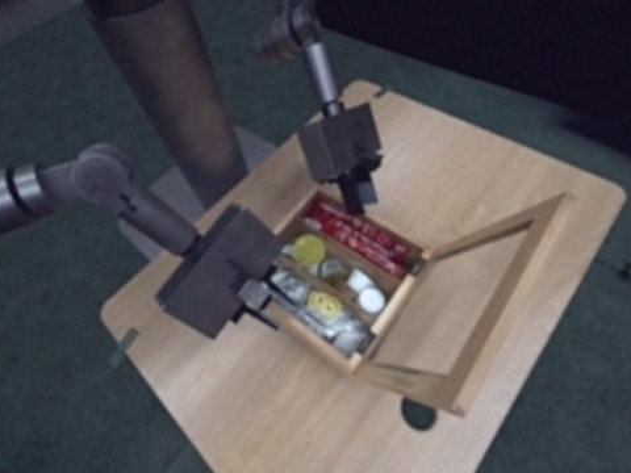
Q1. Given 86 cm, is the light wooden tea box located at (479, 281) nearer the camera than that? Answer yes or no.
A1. yes

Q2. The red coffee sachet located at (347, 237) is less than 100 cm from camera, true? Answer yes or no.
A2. yes

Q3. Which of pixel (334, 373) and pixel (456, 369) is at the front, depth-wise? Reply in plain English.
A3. Pixel (456, 369), by the look of it.

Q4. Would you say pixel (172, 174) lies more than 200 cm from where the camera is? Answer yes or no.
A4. no

